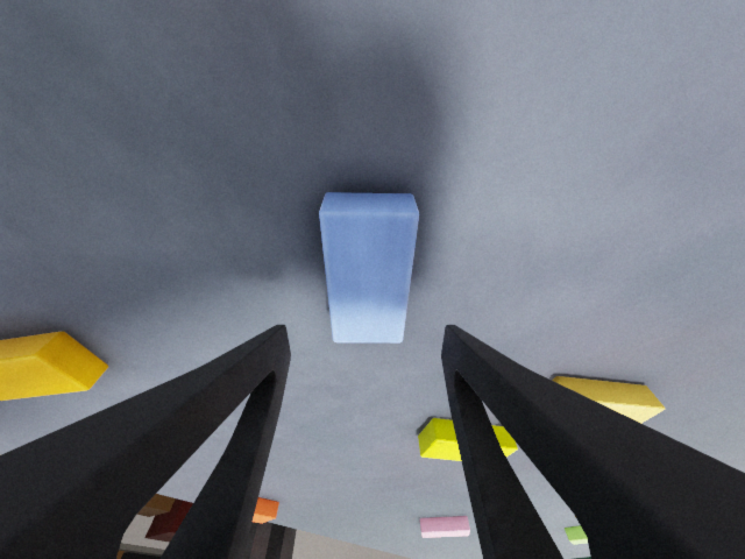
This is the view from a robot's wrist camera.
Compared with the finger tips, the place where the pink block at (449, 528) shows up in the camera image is lower.
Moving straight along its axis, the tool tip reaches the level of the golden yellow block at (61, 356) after 3 centimetres.
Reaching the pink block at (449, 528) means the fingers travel 10 centimetres to the right, 38 centimetres down and 9 centimetres forward.
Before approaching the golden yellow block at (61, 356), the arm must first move 15 centimetres to the left and 3 centimetres down.
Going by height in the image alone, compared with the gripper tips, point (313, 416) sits lower.
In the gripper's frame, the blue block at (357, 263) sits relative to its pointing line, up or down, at 2 centimetres up.
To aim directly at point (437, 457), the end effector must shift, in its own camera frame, down.
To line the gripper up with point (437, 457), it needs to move 5 centimetres to the right.
